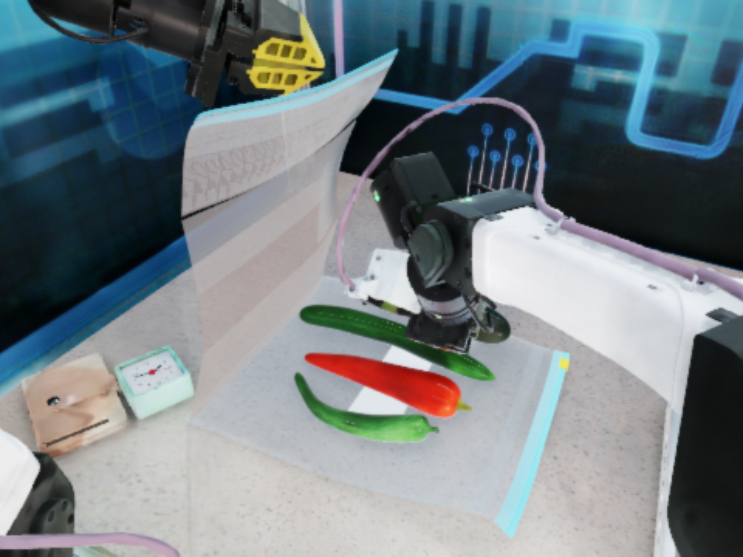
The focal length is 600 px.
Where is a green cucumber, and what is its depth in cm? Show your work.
Position in the image: (359, 321)
Edge pixels: (305, 307), (488, 369)
Apparent span = sqrt((488 - 305)^2 + (369 - 307)^2) = 193 px
Physical span ≈ 21.9 cm
Depth = focal length * physical span / apparent span = 600 * 21.9 / 193 = 68.1 cm
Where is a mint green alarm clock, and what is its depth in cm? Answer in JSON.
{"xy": [164, 373], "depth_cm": 61.0}
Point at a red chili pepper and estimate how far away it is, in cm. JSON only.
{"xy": [400, 379], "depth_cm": 61.0}
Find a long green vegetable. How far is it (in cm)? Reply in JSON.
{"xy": [364, 424], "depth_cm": 57.0}
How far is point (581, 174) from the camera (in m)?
0.90
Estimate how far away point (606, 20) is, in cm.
78.5
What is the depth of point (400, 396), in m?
0.61
